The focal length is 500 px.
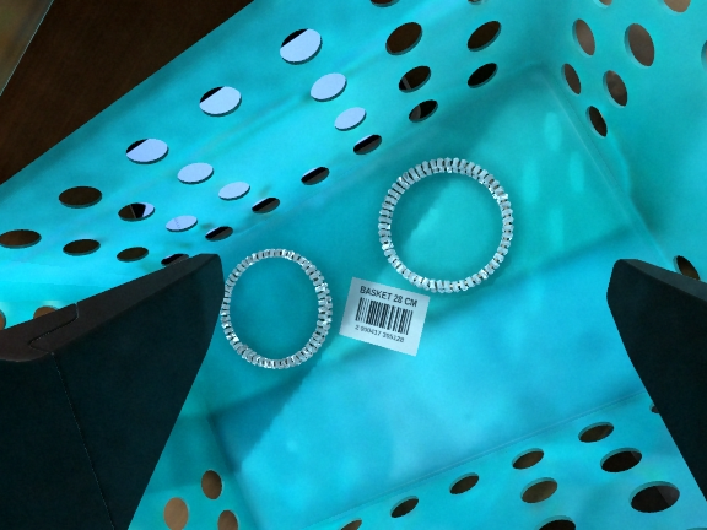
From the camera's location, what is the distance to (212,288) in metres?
0.11

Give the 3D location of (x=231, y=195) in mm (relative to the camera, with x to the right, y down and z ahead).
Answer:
(-68, -38, 276)

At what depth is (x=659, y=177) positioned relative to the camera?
7.41 inches

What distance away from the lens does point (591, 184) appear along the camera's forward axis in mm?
229

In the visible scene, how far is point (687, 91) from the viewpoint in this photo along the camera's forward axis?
15.2 centimetres

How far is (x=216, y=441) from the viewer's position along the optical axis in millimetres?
279

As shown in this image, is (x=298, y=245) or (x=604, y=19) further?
(x=298, y=245)

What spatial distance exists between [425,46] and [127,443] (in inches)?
6.92

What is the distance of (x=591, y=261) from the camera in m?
0.23

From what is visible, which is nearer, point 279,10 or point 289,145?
point 279,10

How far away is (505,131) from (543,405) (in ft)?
0.43

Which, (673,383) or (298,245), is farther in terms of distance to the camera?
(298,245)

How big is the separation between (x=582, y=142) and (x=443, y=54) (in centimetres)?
8.0

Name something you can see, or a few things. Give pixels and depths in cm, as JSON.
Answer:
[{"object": "silver beaded bangle", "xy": [318, 280], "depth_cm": 25.5}]

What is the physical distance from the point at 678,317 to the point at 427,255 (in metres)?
0.17

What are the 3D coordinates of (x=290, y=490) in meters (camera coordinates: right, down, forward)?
(-0.034, 0.121, 0.268)

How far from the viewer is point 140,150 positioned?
295mm

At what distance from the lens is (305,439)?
10.50 inches
